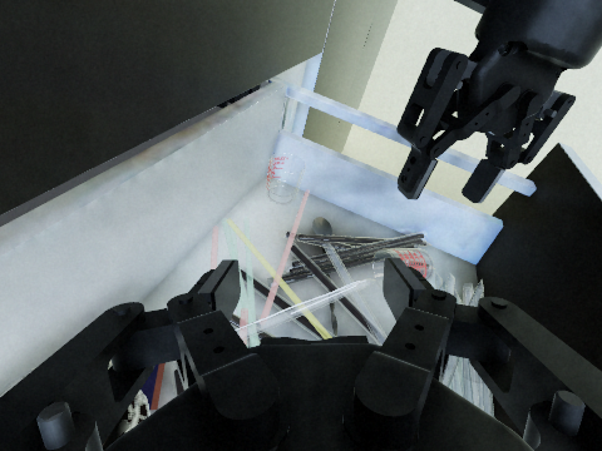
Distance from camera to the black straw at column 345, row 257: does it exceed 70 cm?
No.
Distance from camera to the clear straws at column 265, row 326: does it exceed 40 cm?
No.
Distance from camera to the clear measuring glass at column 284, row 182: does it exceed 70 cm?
No.
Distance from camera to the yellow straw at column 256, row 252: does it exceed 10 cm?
Yes.
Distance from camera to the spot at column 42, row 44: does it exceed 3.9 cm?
Yes.
